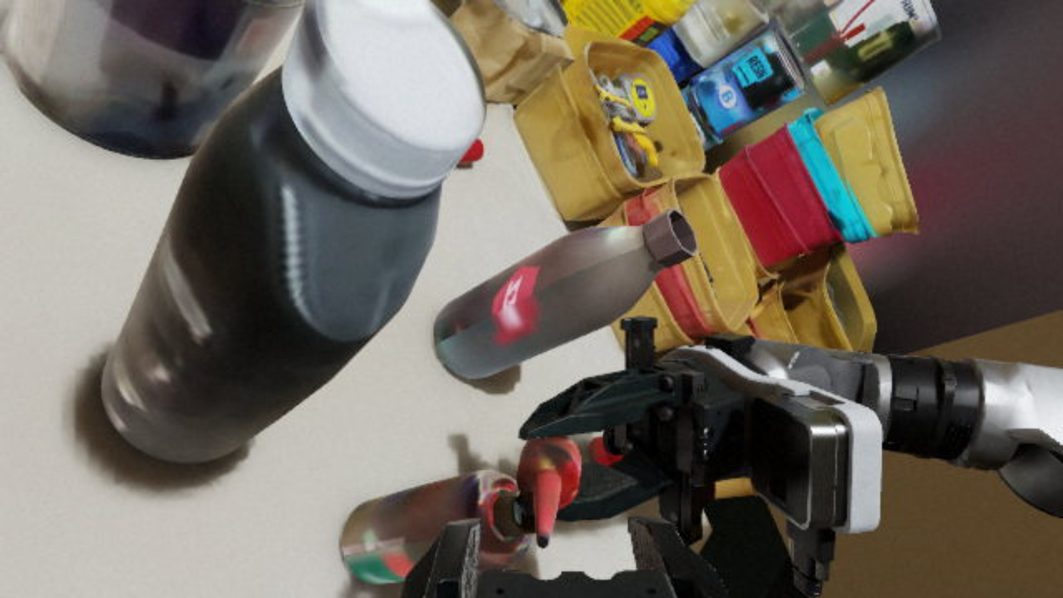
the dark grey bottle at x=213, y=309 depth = 0.158 m
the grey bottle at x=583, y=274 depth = 0.329 m
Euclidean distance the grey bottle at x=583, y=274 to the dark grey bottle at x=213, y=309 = 0.209 m
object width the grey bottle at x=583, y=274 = 0.060 m
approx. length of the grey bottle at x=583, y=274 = 0.193 m
